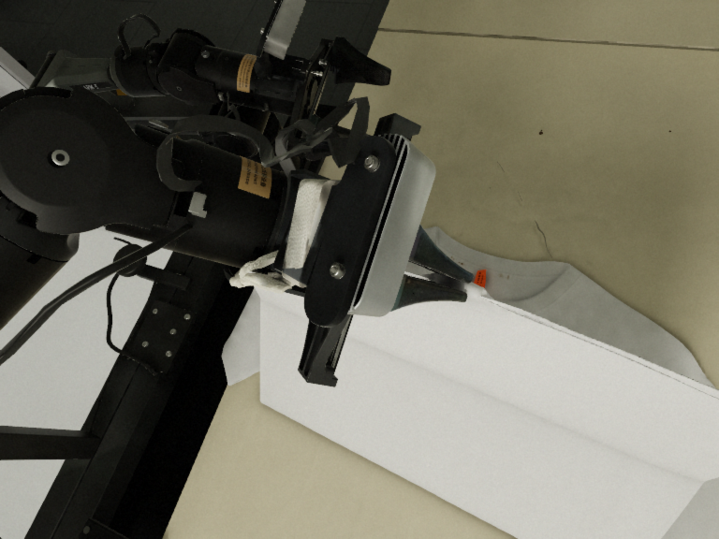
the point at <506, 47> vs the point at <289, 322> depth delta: 237 mm.
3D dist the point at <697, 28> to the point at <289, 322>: 763 mm.
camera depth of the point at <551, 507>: 441 mm.
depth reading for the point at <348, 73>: 537 mm.
